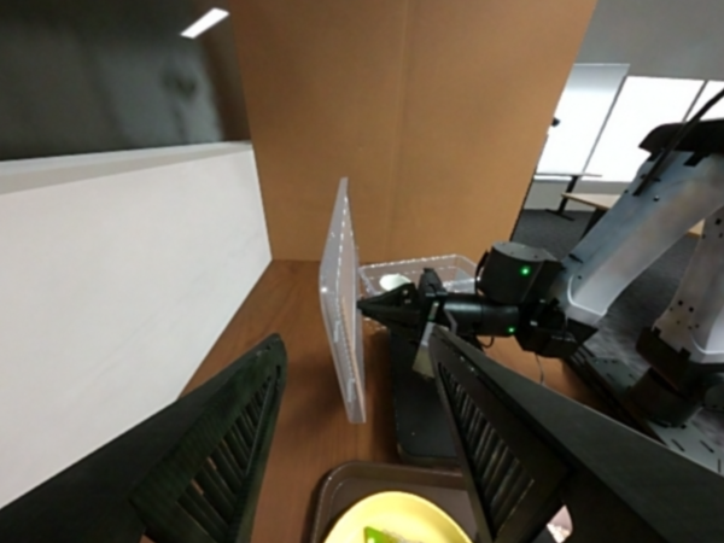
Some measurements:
> Can you measure the clear plastic lid at column 343, row 337 to the yellow plate at column 421, row 523?
About 12.1 inches.
> What's the camera's distance to the yellow plate at column 421, row 523?
About 11.3 inches.
> Is the distance from the camera to the clear plastic lid at column 343, row 337 greater than the distance to the point at column 251, row 344? (Y/N)
N.
> camera to the point at column 278, row 126 distance pls
About 26.6 inches.
> What distance is the point at column 22, row 296 from the camera at?
About 8.8 inches.
